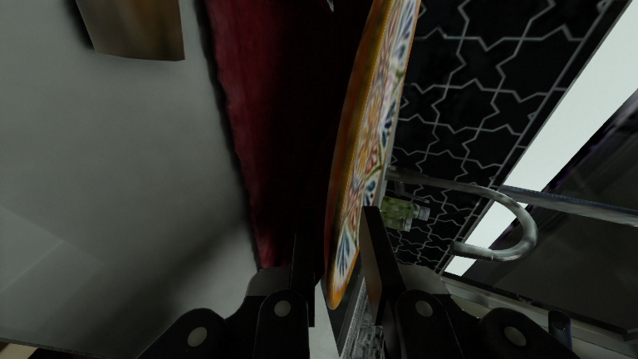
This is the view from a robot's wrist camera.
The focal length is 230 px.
The depth gap between the painted plate at (352, 159) and the farther green bottle at (390, 207) is 0.789 m.
Comparing how far the spot at pixel (333, 185) and the spot at pixel (385, 316) are from the camera, the nearer is the spot at pixel (385, 316).
The distance from the camera to the spot at pixel (6, 309) is 0.038 m.
Measured from the camera, the spot at pixel (447, 181) sits behind the spot at pixel (258, 288) by 0.627 m.
The spot at pixel (414, 37) lies at roughly 0.535 m from the camera.
The spot at pixel (409, 35) appears at a camera distance of 0.234 m.
The spot at pixel (409, 35) and the green bottle at (390, 207) sit about 0.697 m from each other.
